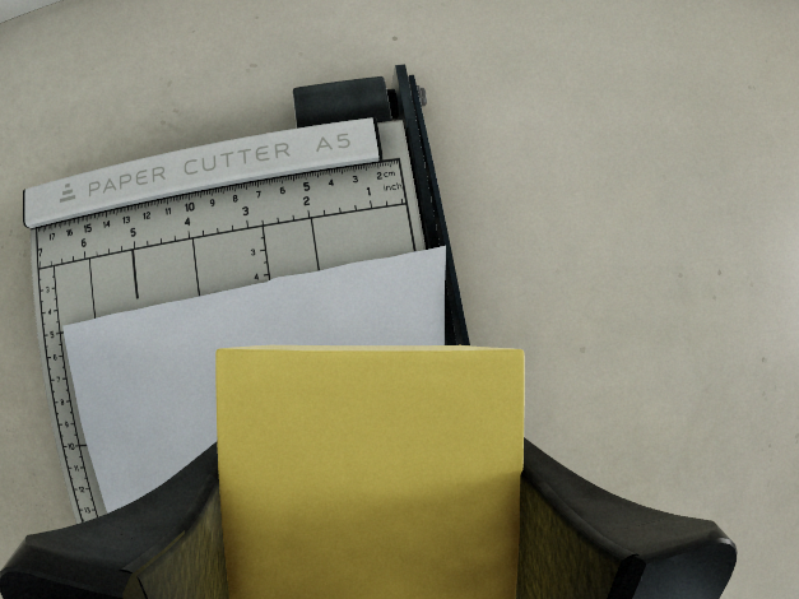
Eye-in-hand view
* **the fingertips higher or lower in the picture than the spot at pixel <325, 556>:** Higher.
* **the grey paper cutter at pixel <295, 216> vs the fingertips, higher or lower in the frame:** Higher.
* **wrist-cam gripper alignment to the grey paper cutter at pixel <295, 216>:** Left by 2.7 centimetres, up by 5.2 centimetres.
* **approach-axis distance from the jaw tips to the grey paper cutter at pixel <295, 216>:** 9.3 centimetres.
